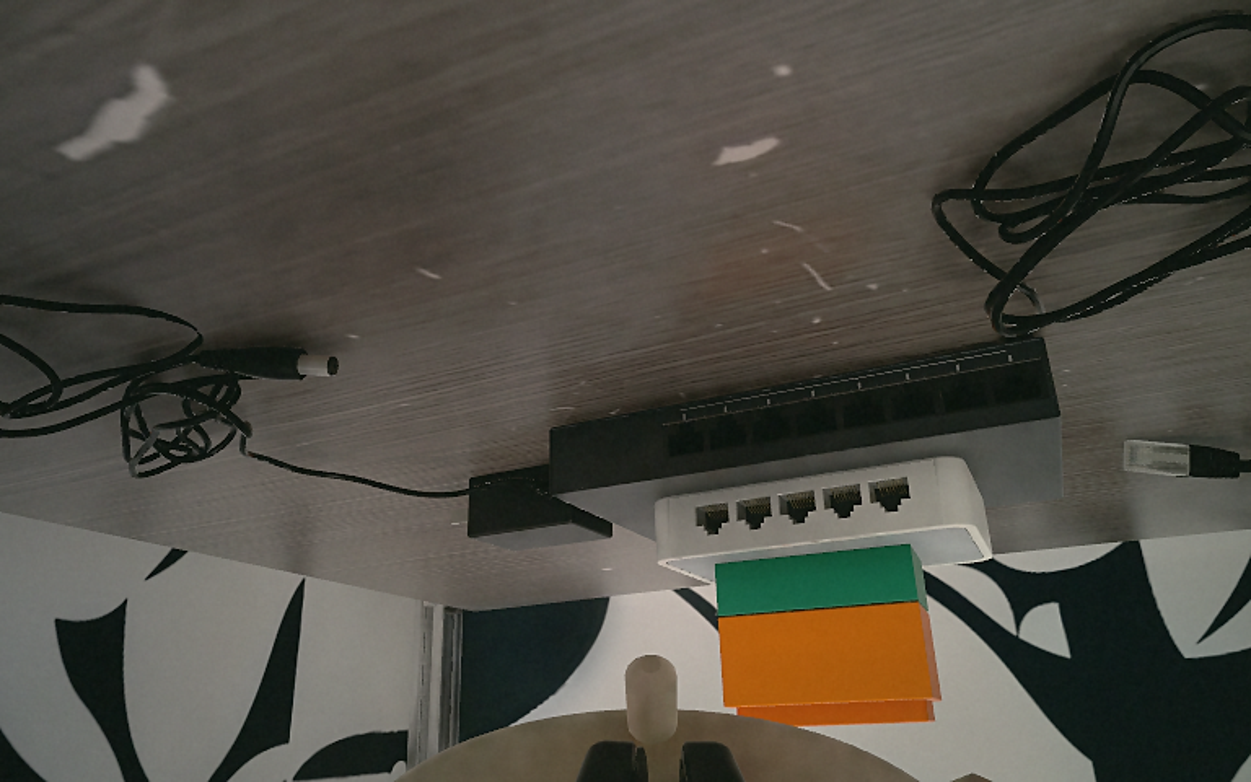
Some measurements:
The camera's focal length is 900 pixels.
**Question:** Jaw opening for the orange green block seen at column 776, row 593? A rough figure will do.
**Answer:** about 2 cm

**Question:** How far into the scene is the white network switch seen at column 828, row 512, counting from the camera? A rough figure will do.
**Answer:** about 28 cm

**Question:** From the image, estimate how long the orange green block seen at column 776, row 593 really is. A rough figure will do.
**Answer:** about 7 cm

